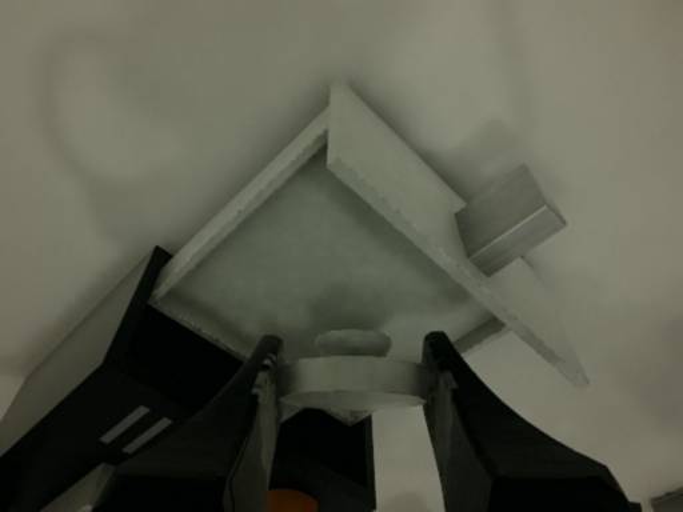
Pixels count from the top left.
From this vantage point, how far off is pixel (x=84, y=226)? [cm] Around 18.8 centimetres.
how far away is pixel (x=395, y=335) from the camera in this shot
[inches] I'd estimate 7.9 inches.
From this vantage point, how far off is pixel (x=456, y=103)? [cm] Around 16.1 centimetres.
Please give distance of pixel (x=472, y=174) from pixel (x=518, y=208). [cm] It's about 4.2 centimetres.
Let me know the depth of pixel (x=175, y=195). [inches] The depth is 7.1 inches.
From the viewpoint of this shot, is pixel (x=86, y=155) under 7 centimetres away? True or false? false
